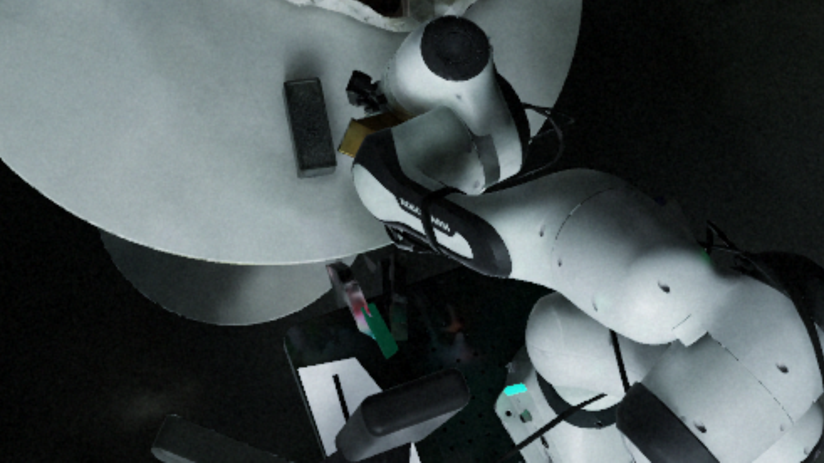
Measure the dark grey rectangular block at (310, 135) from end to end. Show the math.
Real size ≈ 13.1 cm
Edge pixels: (300, 79), (318, 175)
Size in pixels = √((318 - 300)² + (175 - 79)²) = 98 px
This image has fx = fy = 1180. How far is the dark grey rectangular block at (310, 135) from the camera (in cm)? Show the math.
Depth = focal length × real size / size in pixels = 1180 × 13.1 / 98 = 157.7 cm
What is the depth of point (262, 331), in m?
2.526
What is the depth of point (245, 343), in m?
2.511
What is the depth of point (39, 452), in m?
2.358
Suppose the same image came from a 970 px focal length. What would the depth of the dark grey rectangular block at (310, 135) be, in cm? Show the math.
Depth = focal length × real size / size in pixels = 970 × 13.1 / 98 = 129.7 cm
